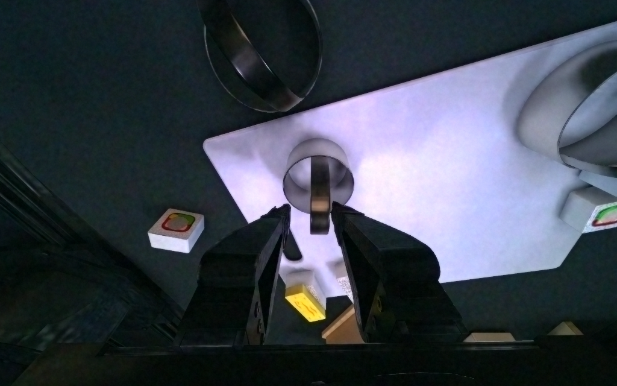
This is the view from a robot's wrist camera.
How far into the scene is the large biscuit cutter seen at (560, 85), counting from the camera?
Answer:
Roughly 13.1 cm
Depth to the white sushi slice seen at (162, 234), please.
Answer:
Roughly 19.5 cm
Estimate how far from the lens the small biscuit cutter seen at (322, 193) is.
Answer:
Roughly 12.1 cm
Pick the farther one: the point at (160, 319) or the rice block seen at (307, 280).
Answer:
The point at (160, 319)
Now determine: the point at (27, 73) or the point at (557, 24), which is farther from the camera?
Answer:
The point at (27, 73)
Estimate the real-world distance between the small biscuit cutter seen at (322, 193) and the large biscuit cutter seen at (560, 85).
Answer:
Roughly 16.9 cm
